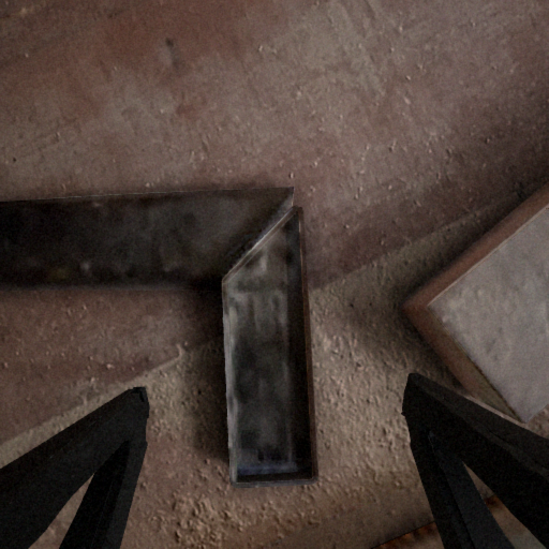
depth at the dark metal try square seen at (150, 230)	13.9 centimeters
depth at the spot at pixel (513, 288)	11.0 centimeters
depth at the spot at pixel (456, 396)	7.3 centimeters
